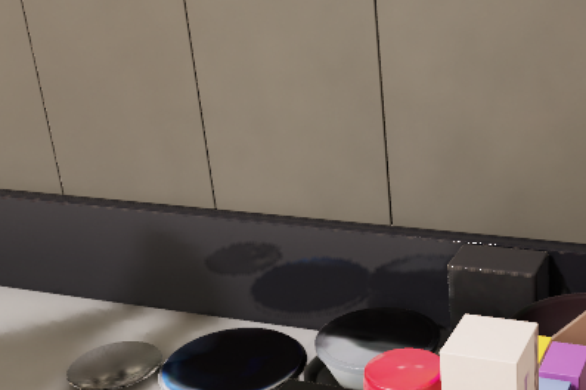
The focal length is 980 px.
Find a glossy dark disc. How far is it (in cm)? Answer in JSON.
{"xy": [186, 374], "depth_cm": 143.1}
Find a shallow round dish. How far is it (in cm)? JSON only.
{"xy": [115, 367], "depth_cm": 145.6}
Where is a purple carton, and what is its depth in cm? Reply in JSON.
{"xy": [561, 361], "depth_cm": 95.5}
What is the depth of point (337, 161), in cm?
142.7
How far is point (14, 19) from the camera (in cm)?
154.9
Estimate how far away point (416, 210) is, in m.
1.41
